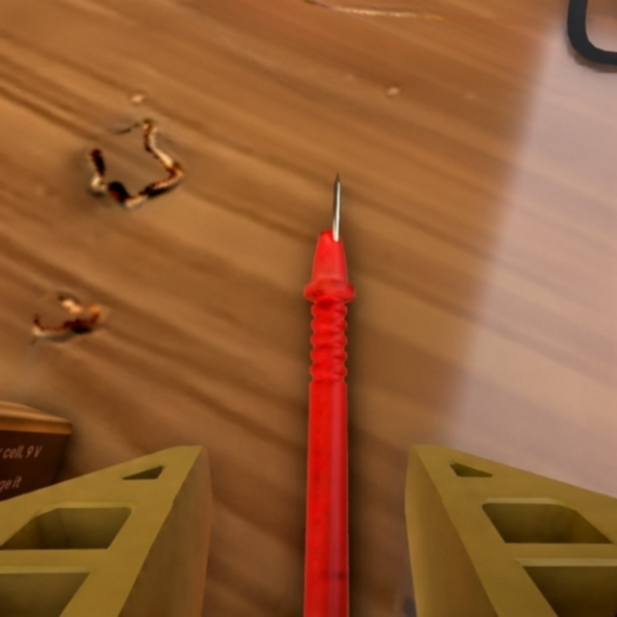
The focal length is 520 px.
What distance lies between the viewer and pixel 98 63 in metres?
0.140

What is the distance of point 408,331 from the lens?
12.0 cm

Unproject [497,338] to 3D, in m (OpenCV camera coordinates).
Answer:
(0.043, 0.007, 0.119)

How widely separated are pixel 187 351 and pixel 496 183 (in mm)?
85

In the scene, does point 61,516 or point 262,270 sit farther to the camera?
point 262,270

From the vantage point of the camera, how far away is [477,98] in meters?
0.136

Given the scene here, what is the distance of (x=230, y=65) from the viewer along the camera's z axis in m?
0.139

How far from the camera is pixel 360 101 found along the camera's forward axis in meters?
0.136

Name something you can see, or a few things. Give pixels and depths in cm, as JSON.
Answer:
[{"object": "black cord", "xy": [606, 58], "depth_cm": 13.5}, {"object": "red probe", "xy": [322, 567], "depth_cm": 9.9}]

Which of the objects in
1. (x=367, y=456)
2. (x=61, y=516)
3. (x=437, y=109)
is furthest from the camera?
(x=437, y=109)

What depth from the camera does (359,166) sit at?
0.429 ft

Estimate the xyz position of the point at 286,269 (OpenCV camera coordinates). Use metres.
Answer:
(-0.005, -0.009, 0.124)

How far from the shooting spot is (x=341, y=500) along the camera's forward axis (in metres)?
0.103

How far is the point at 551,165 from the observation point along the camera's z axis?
0.428ft

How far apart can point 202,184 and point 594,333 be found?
99 millimetres

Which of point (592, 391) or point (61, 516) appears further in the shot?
point (592, 391)

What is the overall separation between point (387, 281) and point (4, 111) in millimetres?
108

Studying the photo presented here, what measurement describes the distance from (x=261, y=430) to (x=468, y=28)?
4.67 inches
